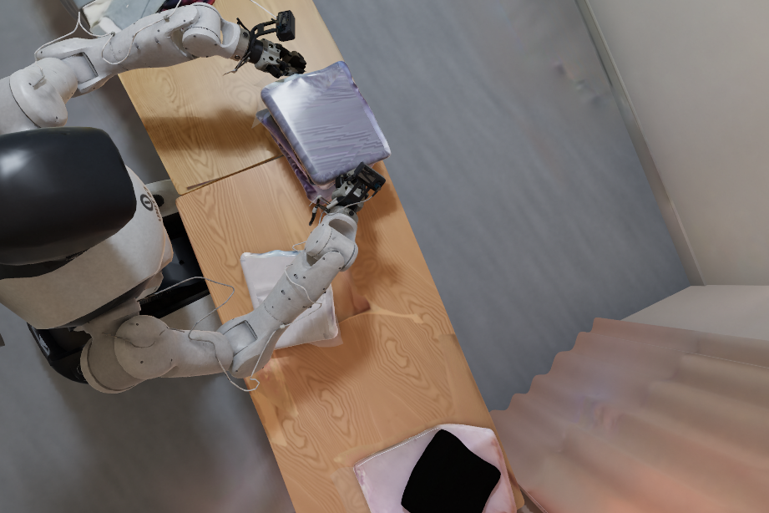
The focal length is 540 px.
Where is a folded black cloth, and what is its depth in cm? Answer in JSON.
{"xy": [447, 488], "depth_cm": 145.2}
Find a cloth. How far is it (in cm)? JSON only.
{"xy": [93, 8], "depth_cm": 150.8}
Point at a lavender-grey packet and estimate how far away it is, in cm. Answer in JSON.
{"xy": [351, 129], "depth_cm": 135.2}
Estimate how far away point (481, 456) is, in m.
1.52
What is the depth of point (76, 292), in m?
0.87
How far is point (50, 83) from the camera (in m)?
1.01
